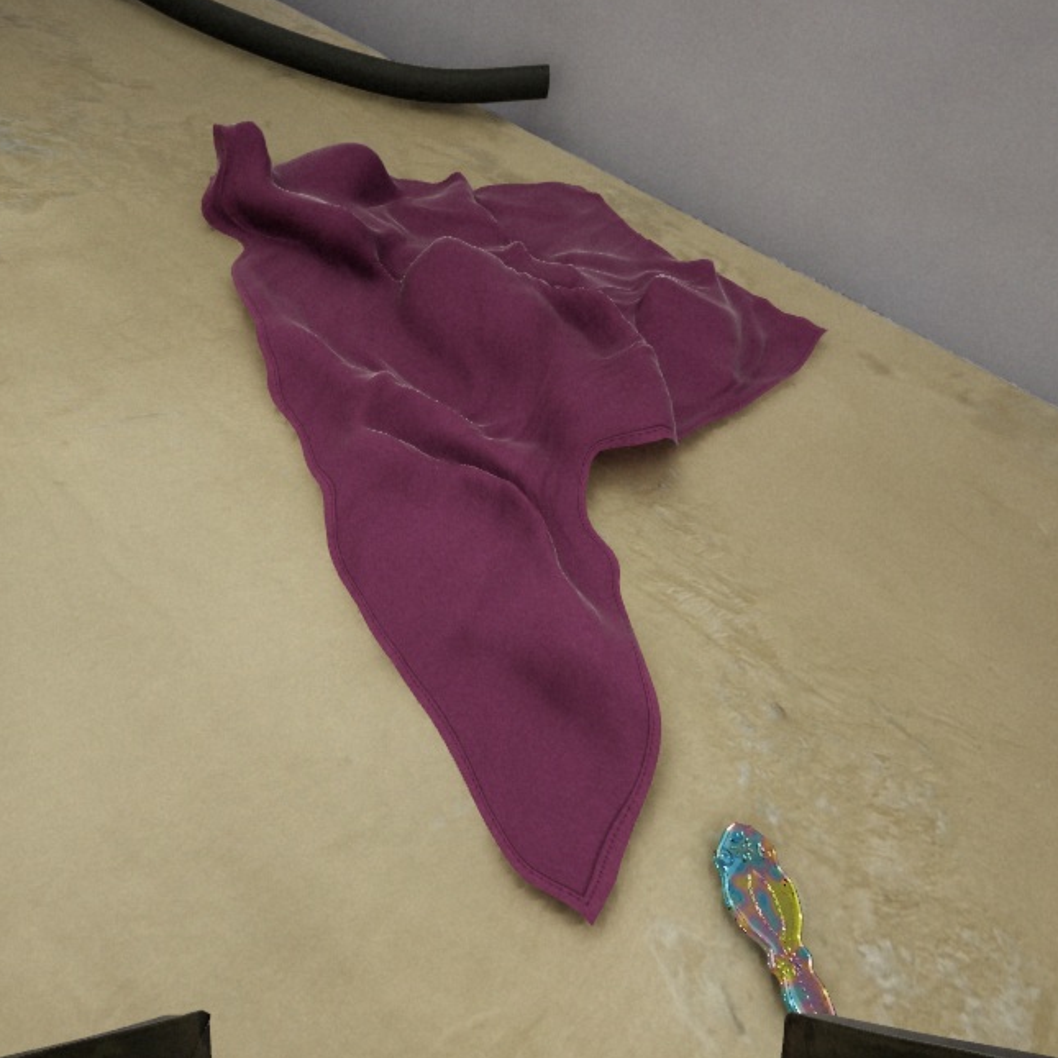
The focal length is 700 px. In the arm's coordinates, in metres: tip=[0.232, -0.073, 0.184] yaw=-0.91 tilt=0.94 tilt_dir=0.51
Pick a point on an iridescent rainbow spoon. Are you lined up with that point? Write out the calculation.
Iridescent rainbow spoon: at (740, 875)
Where the gripper would land, going straight down: (398, 1049)
Error right in the picture ≈ 0.103 m
Error up in the picture ≈ 0.044 m
Picture right, in the arm's axes = (cos(yaw), sin(yaw)) = (cos(-0.91), sin(-0.91)) = (0.614, -0.790)
Picture up, in the arm's axes = (-sin(yaw), cos(yaw)) = (0.790, 0.614)
Move = error right * picture right + error up * picture up = 0.103 * (0.614, -0.790) + 0.044 * (0.790, 0.614) = (0.098, -0.054) m
New position = tip + move = (0.232, -0.073) + (0.098, -0.054) = (0.330, -0.127) m
Length of the move = sqrt(0.098^2 + (-0.054)^2) = 0.112 m
Lined up (within 0.02 m)? 0.112 >= 0.02, so no
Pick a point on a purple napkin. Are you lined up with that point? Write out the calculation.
Purple napkin: at (492, 425)
Where the gripper would land, going straight down: (398, 1049)
Error right in the picture ≈ 0.028 m
Error up in the picture ≈ 0.232 m
Picture right, in the arm's axes = (cos(yaw), sin(yaw)) = (cos(-0.91), sin(-0.91)) = (0.614, -0.790)
Picture up, in the arm's axes = (-sin(yaw), cos(yaw)) = (0.790, 0.614)
Move = error right * picture right + error up * picture up = 0.028 * (0.614, -0.790) + 0.232 * (0.790, 0.614) = (0.200, 0.120) m
New position = tip + move = (0.232, -0.073) + (0.200, 0.120) = (0.432, 0.047) m
Length of the move = sqrt(0.200^2 + 0.120^2) = 0.233 m
Lined up (within 0.02 m)? 0.233 >= 0.02, so no
